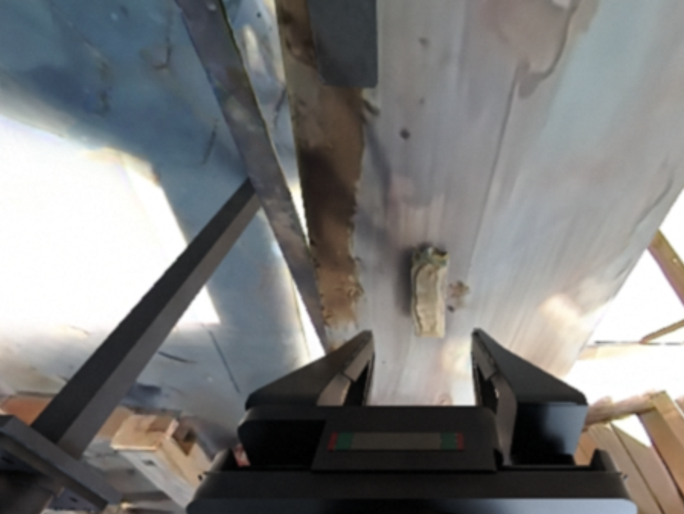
The rough wood offcut at (x=430, y=310) is at a depth of 7.7 inches.
The point at (x=663, y=493) is at a depth of 38.4 inches.
The point at (x=246, y=148) is at a depth of 13.4 inches.
The point at (x=290, y=58) is at a depth of 6.0 inches.
The point at (x=511, y=374) is at a depth of 4.0 inches.
